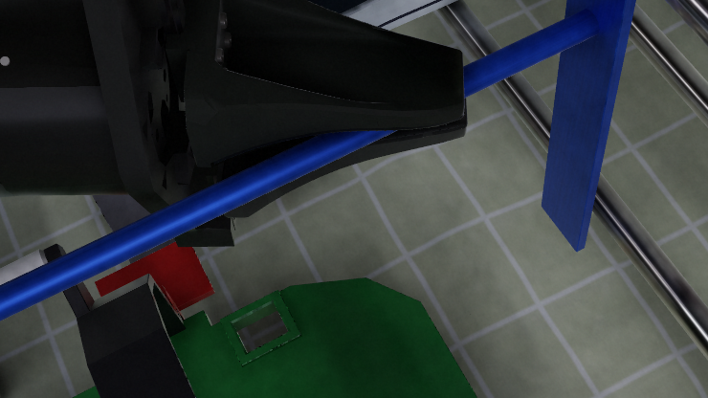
Comparing how far the surface at 631,94 and the silver metal shoe rack @ 609,205 are from the camera, the nearer is the silver metal shoe rack @ 609,205.
Depth-wise, of the surface at 447,250 and the surface at 280,181, the nearer is the surface at 280,181.
Straight-line distance, the silver metal shoe rack @ 609,205 to the surface at 417,291: 0.103 m.
The surface at 417,291 sits 0.475 m from the camera.
The image puts the surface at 675,186 at a depth of 0.485 m.
